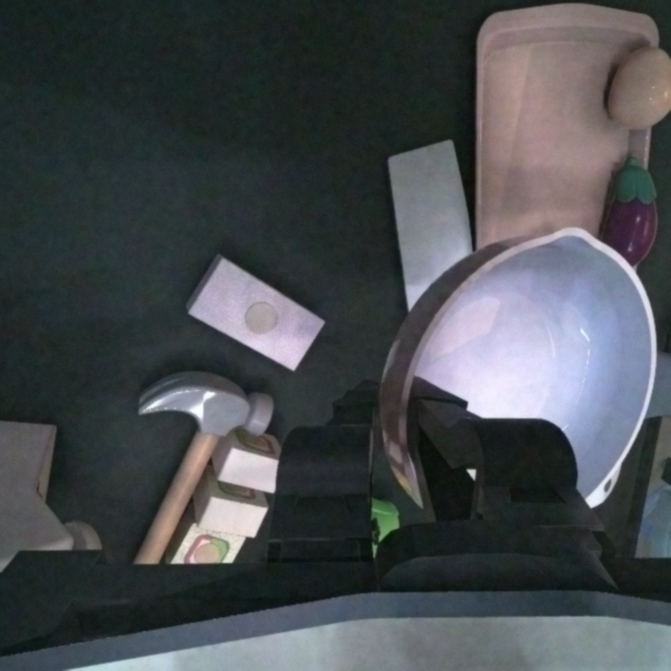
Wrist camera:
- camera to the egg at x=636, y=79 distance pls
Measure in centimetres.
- approximately 30.6 cm
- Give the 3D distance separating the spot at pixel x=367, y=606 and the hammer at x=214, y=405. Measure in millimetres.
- approximately 222 mm
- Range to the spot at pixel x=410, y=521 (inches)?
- approximately 14.9 in
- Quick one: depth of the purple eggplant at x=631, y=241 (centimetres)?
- approximately 34.0 cm
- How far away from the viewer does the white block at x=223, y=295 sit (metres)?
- approximately 0.259 m
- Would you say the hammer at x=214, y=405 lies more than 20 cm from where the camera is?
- yes
